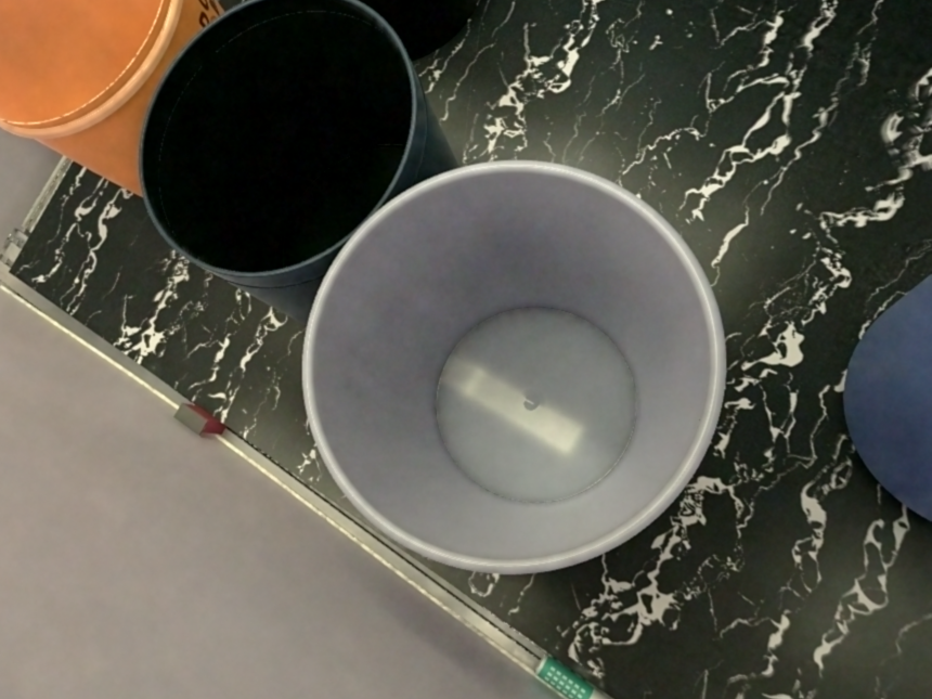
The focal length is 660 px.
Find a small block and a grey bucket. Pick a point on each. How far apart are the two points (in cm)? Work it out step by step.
Small block: at (190, 415), depth: about 72.7 cm
Grey bucket: at (525, 390), depth: about 64.2 cm
Difference in the image plane: about 35.2 cm
Depth difference = 72.7 - 64.2 = 8.5 cm
Total distance = sqrt(difference in the image plane^2 + depth difference^2) = sqrt(35.2^2 + 8.5^2) = 36.2 cm
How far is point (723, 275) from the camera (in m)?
0.609
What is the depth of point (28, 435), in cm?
48.1
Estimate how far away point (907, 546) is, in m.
0.533
